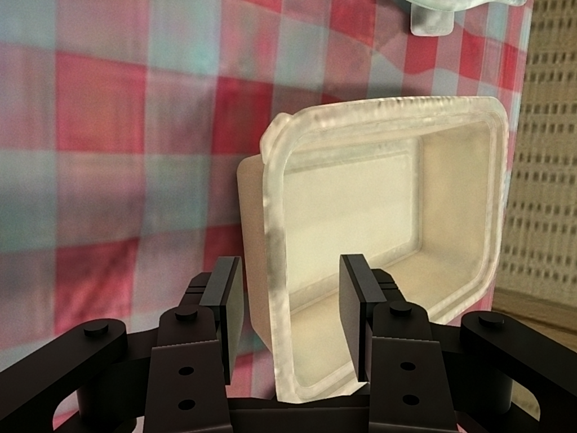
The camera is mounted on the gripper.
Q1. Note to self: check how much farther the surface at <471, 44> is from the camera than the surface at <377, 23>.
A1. Approx. 7.2 centimeters.

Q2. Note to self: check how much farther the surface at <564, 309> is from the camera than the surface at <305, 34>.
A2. Approx. 43.2 centimeters.

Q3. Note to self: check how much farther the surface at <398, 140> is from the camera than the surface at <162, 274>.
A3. Approx. 8.9 centimeters.

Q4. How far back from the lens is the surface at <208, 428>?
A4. Approx. 6.9 centimeters.

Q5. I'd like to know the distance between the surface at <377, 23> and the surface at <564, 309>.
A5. Approx. 55.6 centimeters.

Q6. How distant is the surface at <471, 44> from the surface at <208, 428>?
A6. Approx. 32.9 centimeters.

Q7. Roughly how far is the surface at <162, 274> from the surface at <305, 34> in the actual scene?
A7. Approx. 12.4 centimeters.

